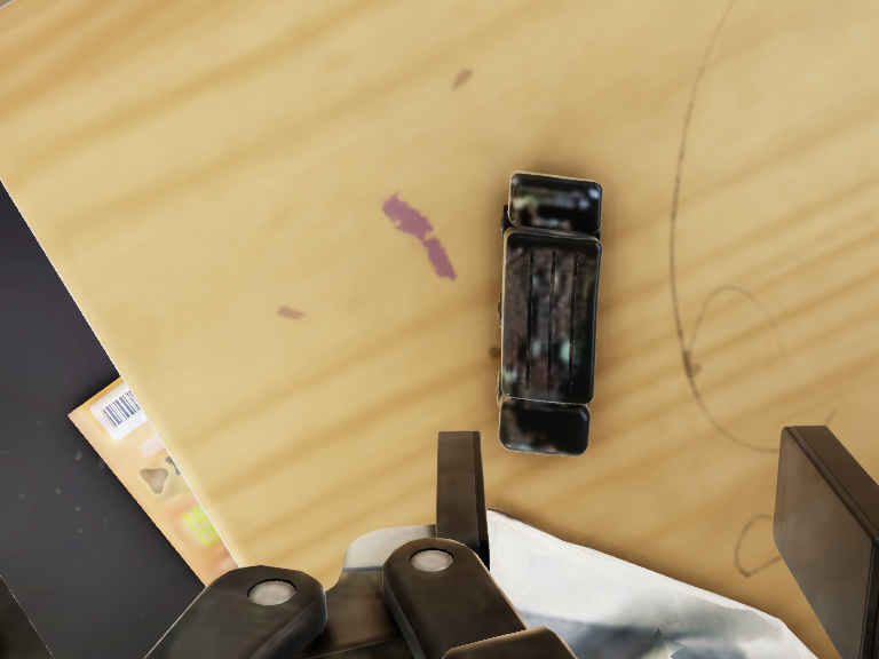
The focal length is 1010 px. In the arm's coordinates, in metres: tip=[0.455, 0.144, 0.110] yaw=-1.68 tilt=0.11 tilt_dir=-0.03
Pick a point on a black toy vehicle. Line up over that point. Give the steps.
Black toy vehicle: at (535, 379)
Going straight down, the gripper lands at: (574, 366)
Error right in the image ≈ -0.010 m
Error up in the image ≈ -0.002 m
Image right, in the arm's axes = (cos(yaw), sin(yaw)) = (cos(-1.68), sin(-1.68)) = (-0.109, -0.994)
Image up, in the arm's axes = (-sin(yaw), cos(yaw)) = (0.994, -0.109)
Move = error right × image right + error up × image up = -0.010 × (-0.109, -0.994) + (-0.002) × (0.994, -0.109) = (-0.001, 0.010) m
New position = tip + move = (0.455, 0.144) + (-0.001, 0.010) = (0.454, 0.154) m
Length of the move = √((-0.001)² + 0.010²) = 0.010 m
Lined up already (within 0.02 m)? 0.010 < 0.02, so yes
